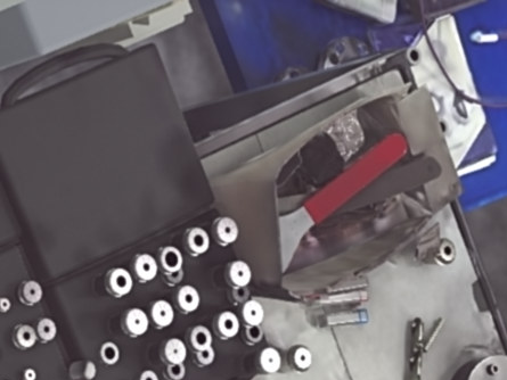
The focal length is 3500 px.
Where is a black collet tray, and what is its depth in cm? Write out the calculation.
Location: (136, 171)
Edges: (54, 56), (127, 245)
Size in the image = sqrt((127 - 54)^2 + (245 - 56)^2) = 203 px
Real size ≈ 22.0 cm
Distance from the camera = focal length * real size / size in the image = 3500 * 22.0 / 203 = 379.3 cm
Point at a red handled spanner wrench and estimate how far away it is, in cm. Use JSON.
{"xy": [364, 167], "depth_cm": 402.9}
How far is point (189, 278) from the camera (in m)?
3.89
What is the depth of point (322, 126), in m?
3.93
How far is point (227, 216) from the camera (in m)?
3.94
